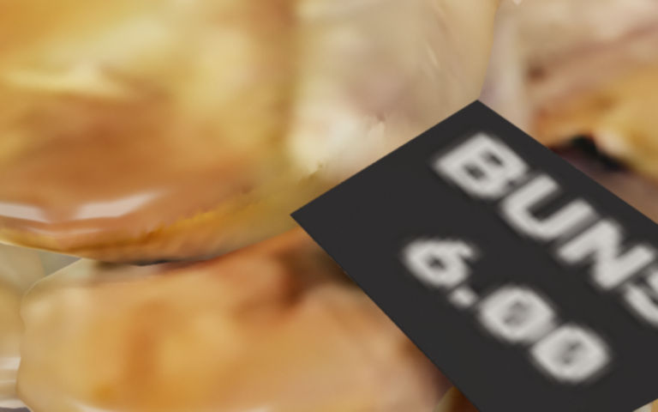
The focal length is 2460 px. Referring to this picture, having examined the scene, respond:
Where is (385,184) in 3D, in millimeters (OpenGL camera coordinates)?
(13, 5, -564)

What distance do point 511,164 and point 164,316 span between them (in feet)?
0.287

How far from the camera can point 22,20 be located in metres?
0.579

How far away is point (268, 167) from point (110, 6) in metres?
0.058

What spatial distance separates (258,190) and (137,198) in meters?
0.030

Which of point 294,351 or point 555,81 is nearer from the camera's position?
point 294,351

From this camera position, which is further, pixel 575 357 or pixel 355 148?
pixel 355 148

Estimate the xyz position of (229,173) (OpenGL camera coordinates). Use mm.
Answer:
(-23, 7, -560)

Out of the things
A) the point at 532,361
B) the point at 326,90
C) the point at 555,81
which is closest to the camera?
the point at 532,361

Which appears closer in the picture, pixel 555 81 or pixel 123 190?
pixel 123 190

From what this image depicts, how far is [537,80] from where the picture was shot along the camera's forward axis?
0.621 meters

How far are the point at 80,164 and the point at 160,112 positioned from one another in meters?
0.024

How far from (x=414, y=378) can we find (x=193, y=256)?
5.8 centimetres

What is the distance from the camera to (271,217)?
0.571 metres

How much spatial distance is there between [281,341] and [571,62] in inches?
4.78

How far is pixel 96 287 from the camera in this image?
562mm

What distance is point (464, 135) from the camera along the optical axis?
573mm

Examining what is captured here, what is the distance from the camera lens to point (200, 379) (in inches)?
21.52

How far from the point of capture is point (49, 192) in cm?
54.7

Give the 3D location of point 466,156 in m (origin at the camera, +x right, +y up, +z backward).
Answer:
(0.032, 0.011, -0.570)

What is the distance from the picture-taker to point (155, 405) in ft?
1.780

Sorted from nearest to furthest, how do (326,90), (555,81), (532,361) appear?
(532,361)
(326,90)
(555,81)

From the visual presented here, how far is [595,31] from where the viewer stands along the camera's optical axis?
0.636 metres
